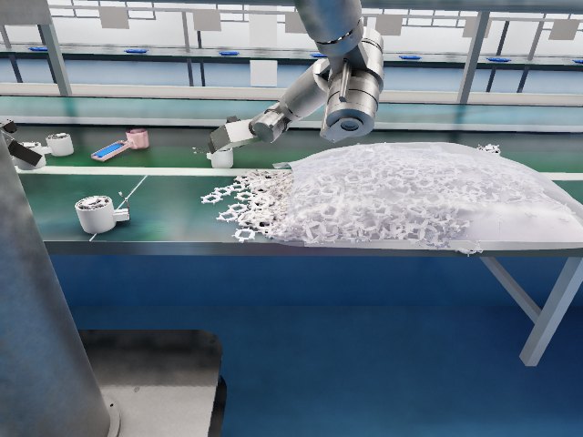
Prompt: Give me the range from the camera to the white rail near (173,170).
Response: roughly 0.958 metres

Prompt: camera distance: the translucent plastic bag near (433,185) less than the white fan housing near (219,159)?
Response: yes

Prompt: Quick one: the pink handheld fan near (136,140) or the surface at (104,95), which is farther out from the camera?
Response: the surface at (104,95)

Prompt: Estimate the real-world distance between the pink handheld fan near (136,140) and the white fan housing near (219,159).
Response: roughly 0.326 metres

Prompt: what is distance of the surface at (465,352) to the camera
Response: roughly 1.400 metres

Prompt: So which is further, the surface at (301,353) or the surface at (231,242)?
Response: the surface at (301,353)

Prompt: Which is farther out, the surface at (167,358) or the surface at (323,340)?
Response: the surface at (323,340)

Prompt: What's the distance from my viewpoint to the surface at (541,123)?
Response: roughly 1.556 metres

